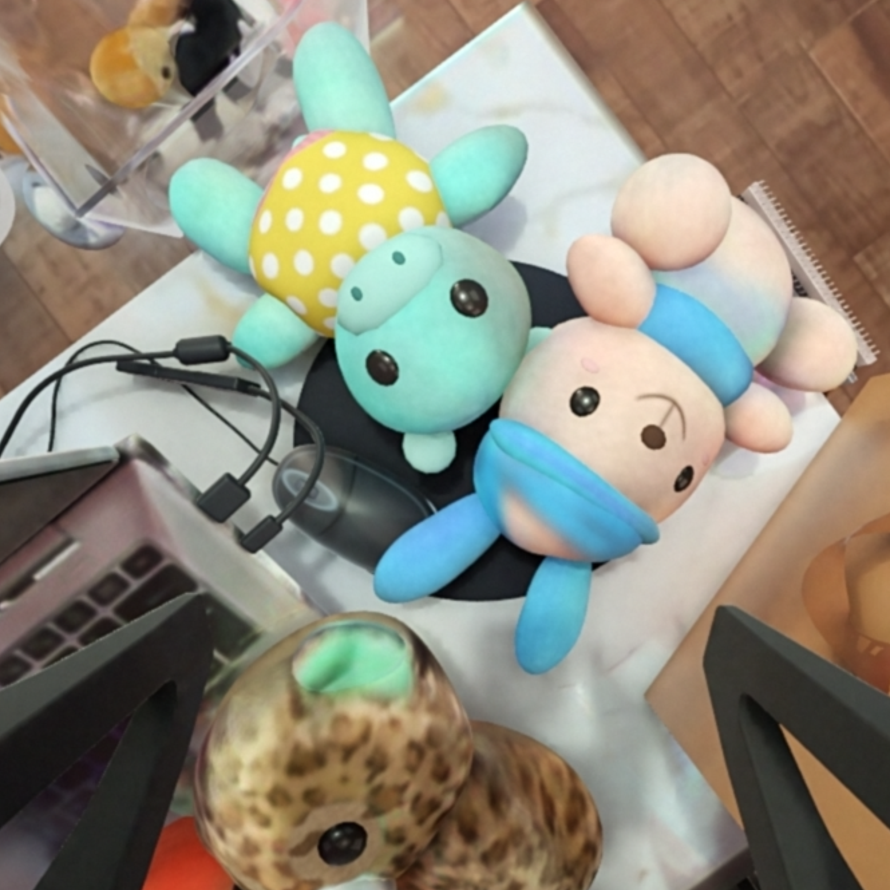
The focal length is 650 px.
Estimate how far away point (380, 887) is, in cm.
23.5
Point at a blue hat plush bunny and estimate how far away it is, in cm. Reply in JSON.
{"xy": [715, 303], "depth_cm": 26.6}
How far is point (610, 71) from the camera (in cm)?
110.4
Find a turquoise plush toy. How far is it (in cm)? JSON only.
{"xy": [324, 234], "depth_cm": 28.3}
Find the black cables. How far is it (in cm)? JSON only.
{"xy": [228, 493], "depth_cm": 25.3}
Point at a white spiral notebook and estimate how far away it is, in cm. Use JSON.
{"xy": [755, 192], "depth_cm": 82.9}
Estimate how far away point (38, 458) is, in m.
0.187
